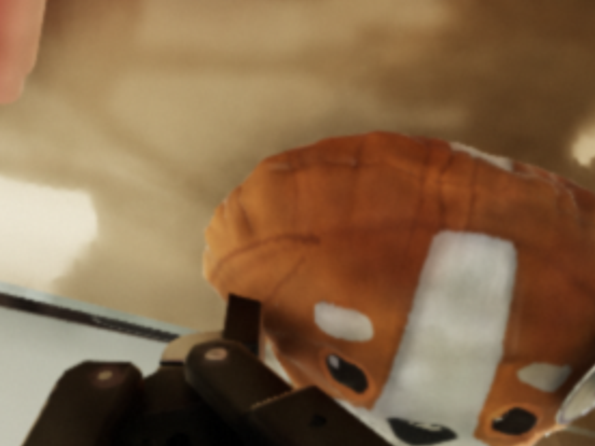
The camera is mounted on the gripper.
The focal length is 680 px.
(1) Next: the spot at pixel (67, 324) or the spot at pixel (559, 436), which is closer to the camera?
Solution: spot at pixel (559, 436)
(2) What's the depth of the spot at pixel (87, 128) in this frame? (Unit: millimeters) Digits only.
Solution: 145
(3) What's the z-distance of the spot at pixel (317, 302) from the camera? (Unit: millimeters) Digits only.
Solution: 135
(4) Please compare the spot at pixel (309, 121) and the spot at pixel (65, 322) and say which is nearer to the camera.
Solution: spot at pixel (309, 121)
(5) Guess how far the spot at pixel (214, 401) is from the lens. (Unit: millimeters) Digits only.
Solution: 107
